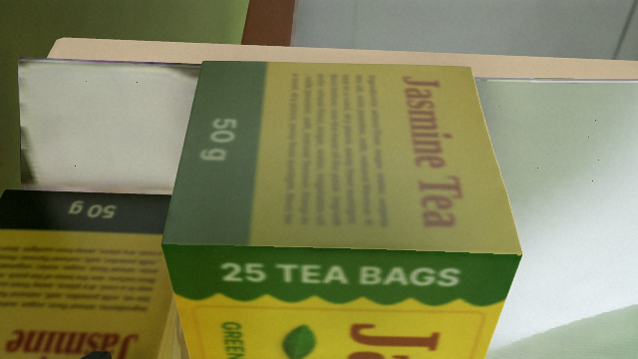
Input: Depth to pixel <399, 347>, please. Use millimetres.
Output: From where the picture was taken, pixel <399, 347> is about 132 millimeters away.
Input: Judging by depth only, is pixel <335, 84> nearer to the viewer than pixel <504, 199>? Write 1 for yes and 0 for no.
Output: 0
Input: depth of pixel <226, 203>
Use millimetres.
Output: Measured from the camera, pixel <226, 203> is 118 millimeters away.
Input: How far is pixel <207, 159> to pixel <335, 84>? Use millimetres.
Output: As the crow flies, pixel <207, 159> to pixel <335, 84> is 34 millimeters.
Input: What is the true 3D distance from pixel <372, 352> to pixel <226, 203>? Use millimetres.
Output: The actual distance between pixel <372, 352> and pixel <226, 203> is close to 43 millimeters.
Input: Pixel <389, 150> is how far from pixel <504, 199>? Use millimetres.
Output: Measured in 3D, the distance from pixel <504, 199> to pixel <389, 150> is 23 millimeters.
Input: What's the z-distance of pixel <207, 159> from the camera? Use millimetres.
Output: Pixel <207, 159> sits 127 millimeters from the camera.
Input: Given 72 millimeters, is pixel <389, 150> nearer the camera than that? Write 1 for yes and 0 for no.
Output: 0
